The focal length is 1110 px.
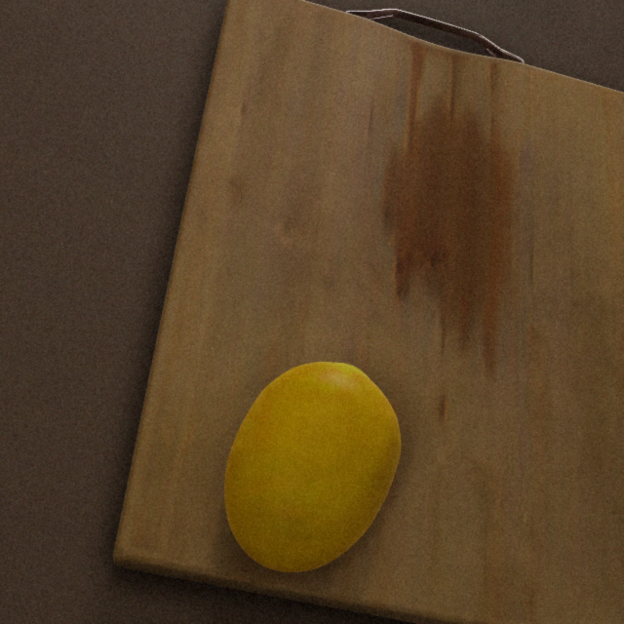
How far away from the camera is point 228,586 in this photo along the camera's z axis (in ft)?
1.463

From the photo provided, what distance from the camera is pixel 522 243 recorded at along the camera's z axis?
568mm

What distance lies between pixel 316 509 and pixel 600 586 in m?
0.154

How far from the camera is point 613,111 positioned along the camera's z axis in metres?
0.637

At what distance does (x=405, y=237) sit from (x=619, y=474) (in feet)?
0.499

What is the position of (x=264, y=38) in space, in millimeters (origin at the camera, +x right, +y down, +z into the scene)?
(-25, -146, 591)

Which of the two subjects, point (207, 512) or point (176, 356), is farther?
point (176, 356)

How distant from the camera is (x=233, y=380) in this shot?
484mm

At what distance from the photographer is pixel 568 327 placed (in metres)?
0.549

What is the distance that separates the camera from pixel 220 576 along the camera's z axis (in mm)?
439

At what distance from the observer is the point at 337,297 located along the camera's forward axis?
52.0cm

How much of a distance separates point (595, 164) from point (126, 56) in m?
0.260

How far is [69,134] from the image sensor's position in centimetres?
54.3

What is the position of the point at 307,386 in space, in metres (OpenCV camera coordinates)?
(-0.002, 0.029, 0.427)

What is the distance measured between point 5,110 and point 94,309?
117 mm

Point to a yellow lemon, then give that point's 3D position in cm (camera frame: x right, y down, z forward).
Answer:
[333,483], at (0.8, 6.3, 40.7)

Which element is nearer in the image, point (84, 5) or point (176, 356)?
point (176, 356)
